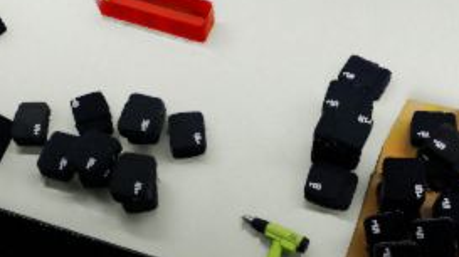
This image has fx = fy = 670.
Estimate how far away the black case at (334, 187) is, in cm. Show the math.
Real span ≈ 18.2 cm
Opposite edges: (306, 178), (354, 194)
Span in the image = √((354 − 306)² + (194 − 178)²) = 51 px
Distance from the camera = focal length × real span / span in the image = 670 × 18.2 / 51 = 239.1 cm
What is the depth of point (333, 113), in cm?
238.1
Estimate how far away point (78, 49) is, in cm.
282.1
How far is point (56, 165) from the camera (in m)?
2.516
